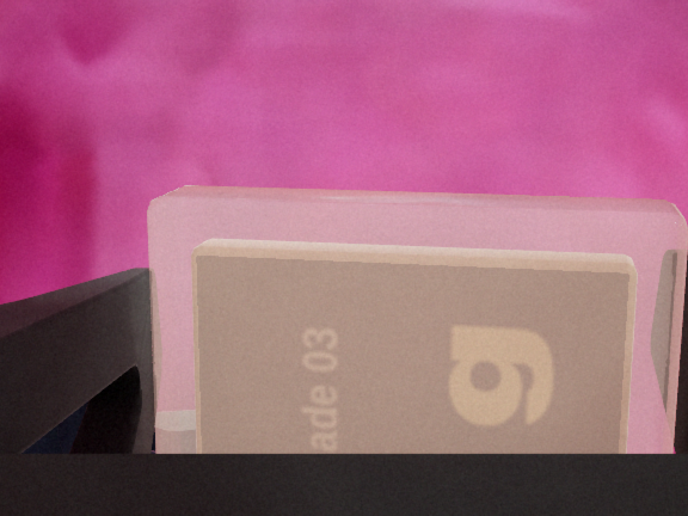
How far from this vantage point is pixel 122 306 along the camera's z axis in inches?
4.45

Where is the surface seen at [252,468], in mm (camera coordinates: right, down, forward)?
(-5, 11, 54)

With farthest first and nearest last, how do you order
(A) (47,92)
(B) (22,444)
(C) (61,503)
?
(A) (47,92)
(B) (22,444)
(C) (61,503)

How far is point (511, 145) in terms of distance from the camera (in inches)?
6.67

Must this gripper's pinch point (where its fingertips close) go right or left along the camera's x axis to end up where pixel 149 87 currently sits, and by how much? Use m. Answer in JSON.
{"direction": "left", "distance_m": 0.038}

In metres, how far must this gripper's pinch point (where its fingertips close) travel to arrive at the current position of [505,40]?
0.056

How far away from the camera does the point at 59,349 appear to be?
0.092m

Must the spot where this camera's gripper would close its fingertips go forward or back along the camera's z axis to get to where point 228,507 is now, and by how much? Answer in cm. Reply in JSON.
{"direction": "back", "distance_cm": 8.2}

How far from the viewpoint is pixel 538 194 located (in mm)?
170

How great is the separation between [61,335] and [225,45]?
85 millimetres

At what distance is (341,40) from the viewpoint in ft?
0.550

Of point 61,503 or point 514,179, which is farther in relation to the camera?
point 514,179

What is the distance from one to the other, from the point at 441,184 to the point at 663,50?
4.1 cm

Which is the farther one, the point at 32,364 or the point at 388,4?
the point at 388,4

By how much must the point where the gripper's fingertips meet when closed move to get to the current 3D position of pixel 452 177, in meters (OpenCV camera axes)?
(0.009, -0.019, 0.034)

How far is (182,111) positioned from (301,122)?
0.74 inches

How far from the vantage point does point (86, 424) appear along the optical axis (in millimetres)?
121

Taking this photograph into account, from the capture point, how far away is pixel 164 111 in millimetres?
167

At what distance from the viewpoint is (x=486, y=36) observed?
0.169 metres

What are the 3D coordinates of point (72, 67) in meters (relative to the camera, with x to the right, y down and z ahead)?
(-0.042, -0.030, 0.166)

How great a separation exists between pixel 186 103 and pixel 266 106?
1.2 centimetres

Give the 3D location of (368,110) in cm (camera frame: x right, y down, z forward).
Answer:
(0.4, -2.3, 16.8)

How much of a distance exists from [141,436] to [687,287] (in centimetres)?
6.5

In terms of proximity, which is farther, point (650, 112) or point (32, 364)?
point (650, 112)

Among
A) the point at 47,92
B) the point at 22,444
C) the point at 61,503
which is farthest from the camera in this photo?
the point at 47,92

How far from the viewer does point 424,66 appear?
16.8cm
